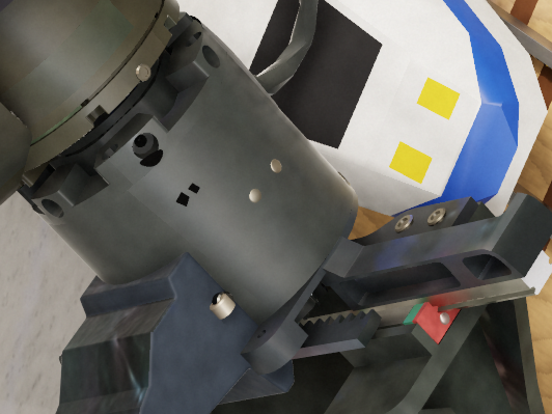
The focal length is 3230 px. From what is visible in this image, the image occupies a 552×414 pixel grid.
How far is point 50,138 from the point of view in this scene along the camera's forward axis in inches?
28.10

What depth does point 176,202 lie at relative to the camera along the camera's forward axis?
2.363 ft

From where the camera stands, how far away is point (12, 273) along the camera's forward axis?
1.06 meters

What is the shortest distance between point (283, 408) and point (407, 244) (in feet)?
0.26

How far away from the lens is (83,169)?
73.1cm

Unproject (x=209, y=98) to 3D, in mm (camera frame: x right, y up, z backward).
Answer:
(-15, 24, -723)

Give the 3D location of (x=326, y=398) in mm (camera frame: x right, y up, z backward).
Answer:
(12, -47, -791)

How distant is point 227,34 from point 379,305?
9.7 centimetres

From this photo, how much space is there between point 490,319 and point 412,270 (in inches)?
1.85

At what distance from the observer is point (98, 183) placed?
2.375 feet

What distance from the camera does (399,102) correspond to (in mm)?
773

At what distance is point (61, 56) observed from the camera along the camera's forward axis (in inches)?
27.80

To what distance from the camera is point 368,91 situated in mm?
777

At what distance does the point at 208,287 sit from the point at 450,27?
0.317 ft

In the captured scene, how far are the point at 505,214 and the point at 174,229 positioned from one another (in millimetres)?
77

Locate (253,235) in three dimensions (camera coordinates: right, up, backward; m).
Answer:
(-0.005, -0.006, -0.727)

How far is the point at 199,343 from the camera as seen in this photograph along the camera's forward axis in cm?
72.3

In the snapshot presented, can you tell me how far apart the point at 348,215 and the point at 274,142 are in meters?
0.03
